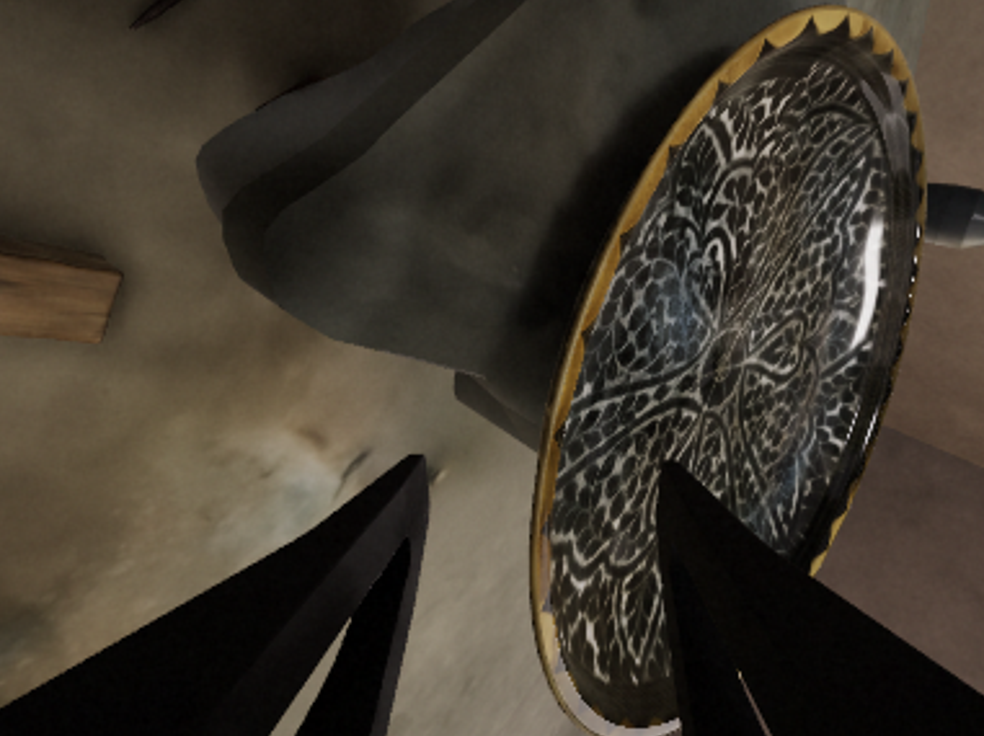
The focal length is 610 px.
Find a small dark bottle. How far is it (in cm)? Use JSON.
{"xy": [964, 223], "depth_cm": 42.8}
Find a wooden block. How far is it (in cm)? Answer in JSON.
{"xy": [40, 275], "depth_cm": 25.5}
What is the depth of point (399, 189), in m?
0.15
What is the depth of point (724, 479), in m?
0.29
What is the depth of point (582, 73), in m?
0.18
